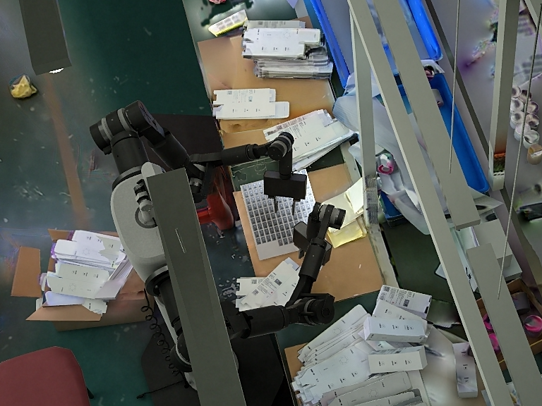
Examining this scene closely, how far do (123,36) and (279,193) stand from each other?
1.75 metres

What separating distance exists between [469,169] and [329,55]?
27.97 inches

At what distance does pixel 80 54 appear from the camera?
580.0 cm

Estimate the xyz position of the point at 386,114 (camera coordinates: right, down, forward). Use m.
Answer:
(0.404, -0.310, 4.495)

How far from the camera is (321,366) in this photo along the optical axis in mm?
4193

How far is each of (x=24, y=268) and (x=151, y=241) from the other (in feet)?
4.61

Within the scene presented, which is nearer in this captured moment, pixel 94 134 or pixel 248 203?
pixel 94 134

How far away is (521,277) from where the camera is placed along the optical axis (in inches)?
169.97

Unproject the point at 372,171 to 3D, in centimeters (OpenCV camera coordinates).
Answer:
(32.5, -10.1, 412.4)

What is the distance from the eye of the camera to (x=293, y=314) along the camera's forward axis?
388.6 cm

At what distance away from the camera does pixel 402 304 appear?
4254mm

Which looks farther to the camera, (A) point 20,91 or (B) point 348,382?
(A) point 20,91

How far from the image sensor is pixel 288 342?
14.083ft

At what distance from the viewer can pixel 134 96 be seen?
566.6 cm

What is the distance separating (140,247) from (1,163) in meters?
1.96

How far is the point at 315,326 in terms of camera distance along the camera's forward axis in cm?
431.0

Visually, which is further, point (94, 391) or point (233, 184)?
point (94, 391)
